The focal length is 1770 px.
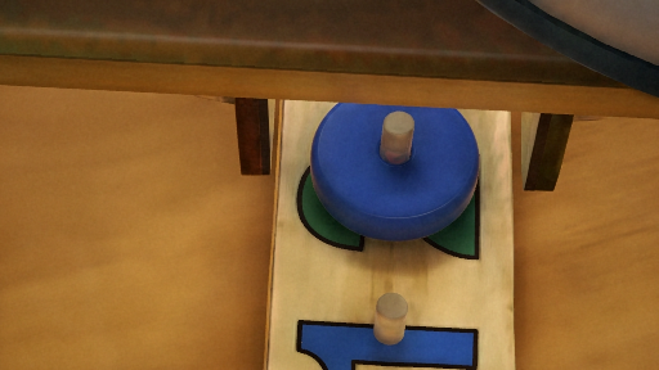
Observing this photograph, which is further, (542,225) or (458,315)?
(542,225)

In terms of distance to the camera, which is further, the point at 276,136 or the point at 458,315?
the point at 276,136

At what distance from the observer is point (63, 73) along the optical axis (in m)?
0.212

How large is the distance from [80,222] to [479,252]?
0.307 ft

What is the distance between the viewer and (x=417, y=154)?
15.73 inches

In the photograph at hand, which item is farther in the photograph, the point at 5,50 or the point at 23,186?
the point at 23,186

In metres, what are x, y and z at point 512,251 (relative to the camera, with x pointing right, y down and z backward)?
(0.041, 0.015, -0.399)

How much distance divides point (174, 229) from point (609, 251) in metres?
0.102

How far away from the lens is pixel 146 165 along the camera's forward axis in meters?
0.423

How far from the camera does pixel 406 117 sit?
0.391 meters

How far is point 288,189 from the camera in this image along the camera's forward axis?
40.6cm

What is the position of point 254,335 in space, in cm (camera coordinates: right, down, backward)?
(-1.7, 3.4, -40.0)

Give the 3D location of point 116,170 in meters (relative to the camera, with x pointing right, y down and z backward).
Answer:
(-0.051, -0.004, -0.423)

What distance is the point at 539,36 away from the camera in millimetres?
108

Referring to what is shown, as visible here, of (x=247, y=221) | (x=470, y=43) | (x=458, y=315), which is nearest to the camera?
(x=470, y=43)

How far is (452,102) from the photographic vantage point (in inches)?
8.55

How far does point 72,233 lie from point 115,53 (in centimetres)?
21.5

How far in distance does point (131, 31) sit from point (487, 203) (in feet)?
0.699

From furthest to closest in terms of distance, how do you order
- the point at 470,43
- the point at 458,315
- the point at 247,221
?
the point at 247,221 → the point at 458,315 → the point at 470,43

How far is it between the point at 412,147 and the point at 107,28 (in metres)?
0.204

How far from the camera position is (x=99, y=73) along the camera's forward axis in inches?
8.31

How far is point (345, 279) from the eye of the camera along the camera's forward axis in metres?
0.394

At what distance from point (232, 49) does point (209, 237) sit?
0.213 meters
